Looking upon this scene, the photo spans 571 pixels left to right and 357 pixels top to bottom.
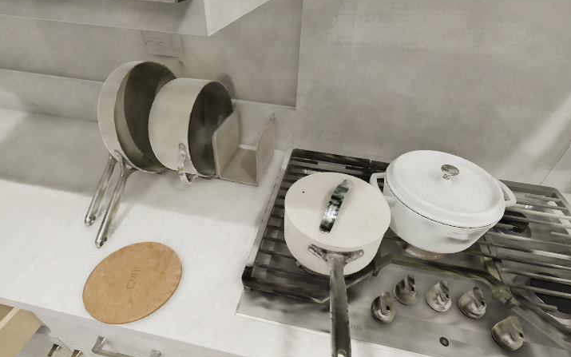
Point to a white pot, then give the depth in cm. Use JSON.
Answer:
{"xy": [438, 232], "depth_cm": 57.1}

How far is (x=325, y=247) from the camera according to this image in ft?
1.65

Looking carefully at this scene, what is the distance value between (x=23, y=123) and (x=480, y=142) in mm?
1531

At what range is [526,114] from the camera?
2.527 ft

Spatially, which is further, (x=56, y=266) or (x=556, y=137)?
(x=556, y=137)

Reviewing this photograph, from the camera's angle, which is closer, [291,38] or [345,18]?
[345,18]

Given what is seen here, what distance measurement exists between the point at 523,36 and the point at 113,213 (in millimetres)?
1038

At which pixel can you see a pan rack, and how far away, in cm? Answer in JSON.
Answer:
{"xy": [238, 164], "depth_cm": 92.0}

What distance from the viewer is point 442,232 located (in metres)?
0.56

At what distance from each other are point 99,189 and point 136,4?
615 millimetres

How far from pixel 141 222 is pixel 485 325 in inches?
30.60

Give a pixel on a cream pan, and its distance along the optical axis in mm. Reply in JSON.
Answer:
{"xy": [124, 127], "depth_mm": 794}

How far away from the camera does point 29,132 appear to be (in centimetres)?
102.2

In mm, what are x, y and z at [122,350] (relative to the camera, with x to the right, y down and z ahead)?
(-384, 405, 689)

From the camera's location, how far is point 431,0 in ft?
2.18

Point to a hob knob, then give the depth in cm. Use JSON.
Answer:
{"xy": [512, 335], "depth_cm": 50.7}

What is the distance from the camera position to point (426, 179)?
25.16 inches

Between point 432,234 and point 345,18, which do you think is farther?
point 345,18

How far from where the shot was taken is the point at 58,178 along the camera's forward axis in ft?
2.77

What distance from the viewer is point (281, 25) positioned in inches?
30.75

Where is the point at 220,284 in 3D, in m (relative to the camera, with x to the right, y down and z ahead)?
(-0.134, 0.220, 0.605)

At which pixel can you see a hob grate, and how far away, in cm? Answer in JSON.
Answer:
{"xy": [291, 288], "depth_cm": 55.3}
